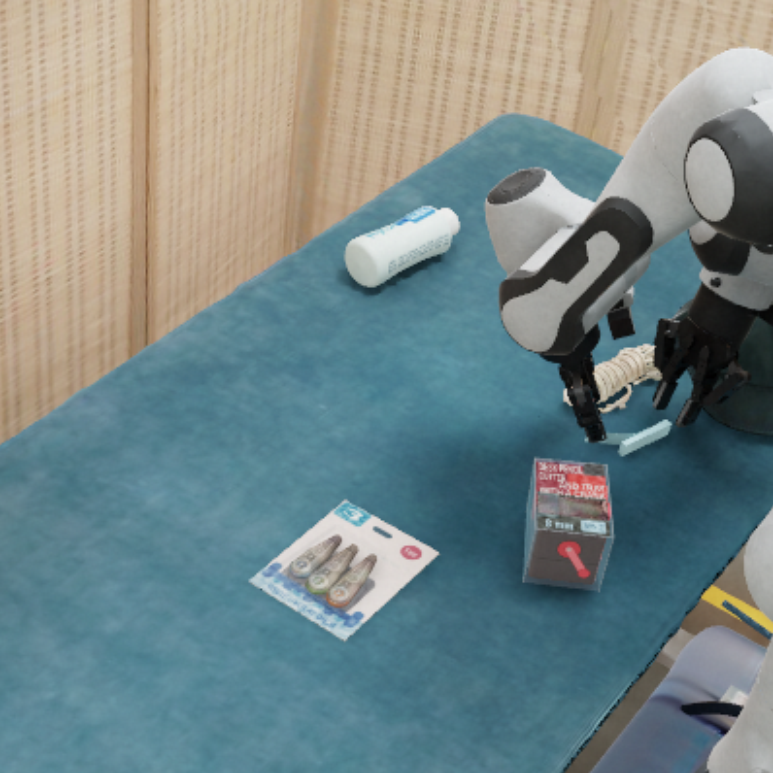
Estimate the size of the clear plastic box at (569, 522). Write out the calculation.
True size: about 13.8 cm
Edge pixels: (564, 586), (575, 462)
Size in the image = sqrt((575 - 564)^2 + (586 - 462)^2) = 124 px
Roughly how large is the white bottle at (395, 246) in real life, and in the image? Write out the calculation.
True size: about 15.3 cm
Edge pixels: (347, 270), (446, 221)
Size in the image = sqrt((446 - 347)^2 + (270 - 221)^2) = 110 px
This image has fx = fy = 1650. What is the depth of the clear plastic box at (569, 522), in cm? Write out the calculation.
Depth = focal length * true size / size in the image = 1650 * 13.8 / 124 = 183.6 cm
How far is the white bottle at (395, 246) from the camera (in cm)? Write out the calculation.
Depth = focal length * true size / size in the image = 1650 * 15.3 / 110 = 229.5 cm
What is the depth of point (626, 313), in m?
1.800
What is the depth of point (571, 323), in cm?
163.1
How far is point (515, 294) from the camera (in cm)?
165.1
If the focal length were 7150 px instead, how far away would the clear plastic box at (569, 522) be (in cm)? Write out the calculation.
Depth = focal length * true size / size in the image = 7150 * 13.8 / 124 = 795.7 cm
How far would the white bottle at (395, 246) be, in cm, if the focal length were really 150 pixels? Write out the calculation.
Depth = focal length * true size / size in the image = 150 * 15.3 / 110 = 20.9 cm
